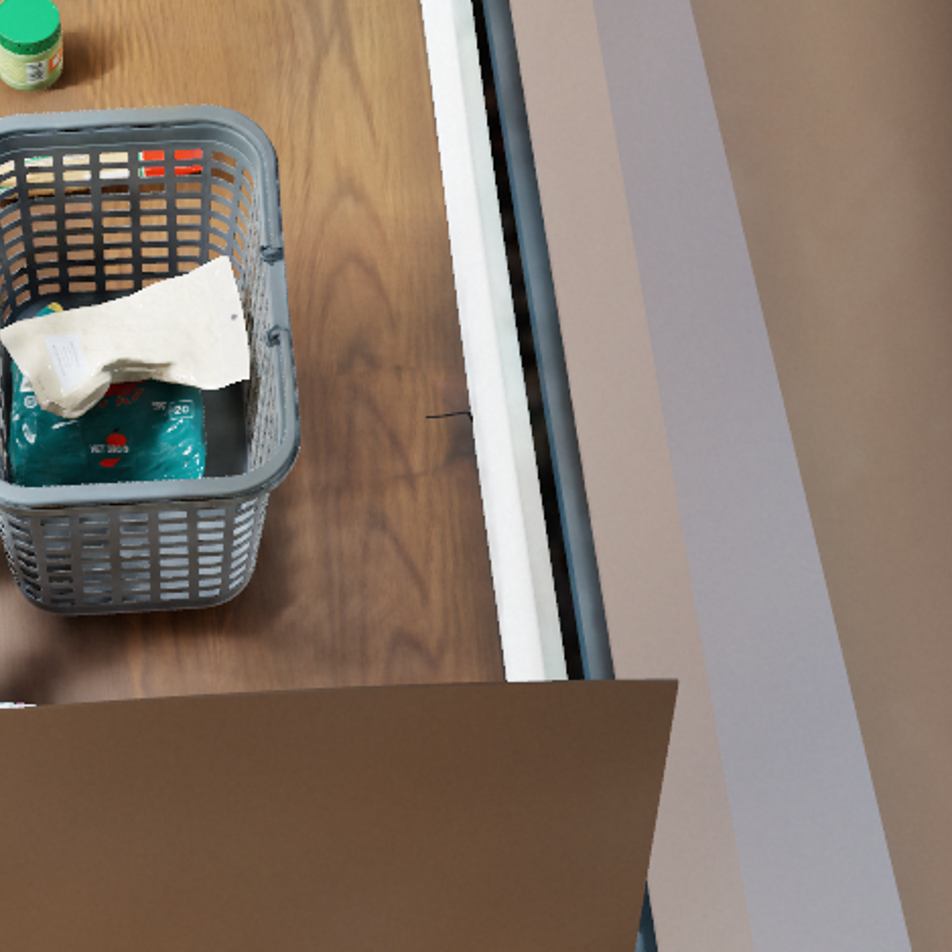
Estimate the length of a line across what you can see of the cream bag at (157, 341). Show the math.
True size ≈ 20.9 cm
Edges: (30, 383), (243, 314)
Size in the image = √((243 - 30)² + (383 - 314)²) = 224 px
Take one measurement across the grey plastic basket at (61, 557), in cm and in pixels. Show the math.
True size ≈ 46.8 cm
Edges: (111, 109), (139, 610)
Size in the image = √((139 - 111)² + (610 - 109)²) = 502 px
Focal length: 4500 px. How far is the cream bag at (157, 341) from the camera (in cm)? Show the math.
Distance from the camera = focal length × true size / size in the image = 4500 × 20.9 / 224 = 419.9 cm
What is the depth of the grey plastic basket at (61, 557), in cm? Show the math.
Distance from the camera = focal length × true size / size in the image = 4500 × 46.8 / 502 = 419.5 cm
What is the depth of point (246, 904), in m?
3.466
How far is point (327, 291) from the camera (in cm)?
444.3
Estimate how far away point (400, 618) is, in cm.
421.8
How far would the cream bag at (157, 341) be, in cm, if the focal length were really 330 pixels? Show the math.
Distance from the camera = focal length × true size / size in the image = 330 × 20.9 / 224 = 30.8 cm
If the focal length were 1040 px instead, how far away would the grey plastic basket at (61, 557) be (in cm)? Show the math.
Distance from the camera = focal length × true size / size in the image = 1040 × 46.8 / 502 = 97.0 cm
